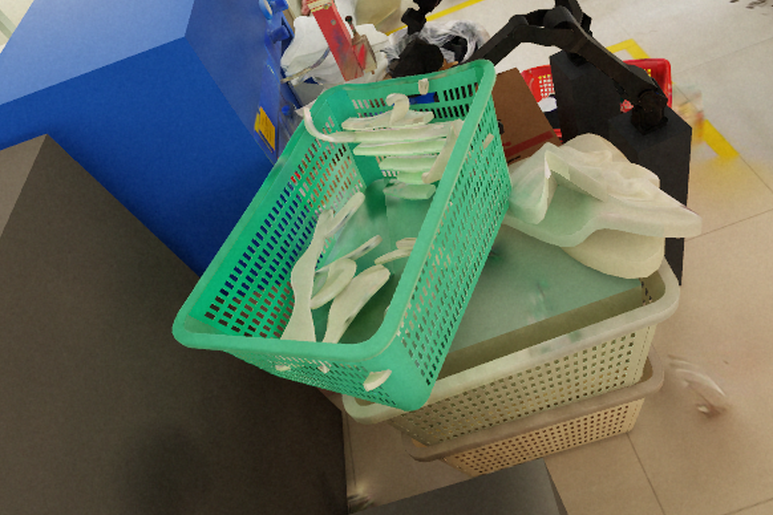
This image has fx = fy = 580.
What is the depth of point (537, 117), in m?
1.650
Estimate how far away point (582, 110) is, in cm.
165.1
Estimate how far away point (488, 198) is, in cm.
104.3
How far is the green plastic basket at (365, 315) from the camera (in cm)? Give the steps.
Real size ≈ 60.8 cm
Opposite edges: (292, 380), (420, 74)
Size in pixels = sqrt((420 - 292)^2 + (380 - 74)^2) = 332 px
Depth = focal length * real size / size in pixels = 580 * 60.8 / 332 = 106.2 cm
